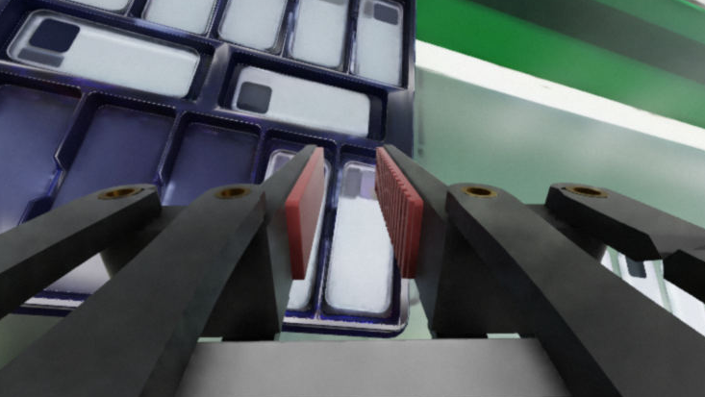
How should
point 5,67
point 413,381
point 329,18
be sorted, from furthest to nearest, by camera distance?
1. point 329,18
2. point 5,67
3. point 413,381

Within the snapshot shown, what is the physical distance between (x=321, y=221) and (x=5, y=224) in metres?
0.22

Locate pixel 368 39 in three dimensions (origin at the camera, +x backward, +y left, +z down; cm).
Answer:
(-30.7, -1.8, -18.3)

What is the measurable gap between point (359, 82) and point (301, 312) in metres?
0.22

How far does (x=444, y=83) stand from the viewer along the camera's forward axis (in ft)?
1.21

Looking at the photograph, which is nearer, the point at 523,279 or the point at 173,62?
the point at 523,279

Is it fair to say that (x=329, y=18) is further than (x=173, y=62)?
Yes

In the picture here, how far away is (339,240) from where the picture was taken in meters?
0.23

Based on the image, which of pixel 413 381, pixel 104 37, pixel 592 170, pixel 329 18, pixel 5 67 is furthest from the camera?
pixel 592 170

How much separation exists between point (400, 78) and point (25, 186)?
33.2cm

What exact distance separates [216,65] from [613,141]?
566 mm

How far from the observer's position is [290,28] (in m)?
0.28

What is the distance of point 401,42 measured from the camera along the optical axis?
312 millimetres

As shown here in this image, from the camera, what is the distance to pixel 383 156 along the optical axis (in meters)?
0.10

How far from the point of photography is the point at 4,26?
209 millimetres

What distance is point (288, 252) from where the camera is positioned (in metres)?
0.06

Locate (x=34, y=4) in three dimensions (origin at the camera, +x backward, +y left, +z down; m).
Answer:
(-0.220, 0.267, -0.162)

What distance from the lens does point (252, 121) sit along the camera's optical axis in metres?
0.23

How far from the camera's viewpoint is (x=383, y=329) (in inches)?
8.05

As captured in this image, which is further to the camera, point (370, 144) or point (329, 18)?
point (329, 18)

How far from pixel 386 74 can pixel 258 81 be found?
5.44 inches

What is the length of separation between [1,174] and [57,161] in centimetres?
3.8

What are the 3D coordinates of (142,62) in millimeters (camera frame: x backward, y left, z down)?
(-233, 186, -120)
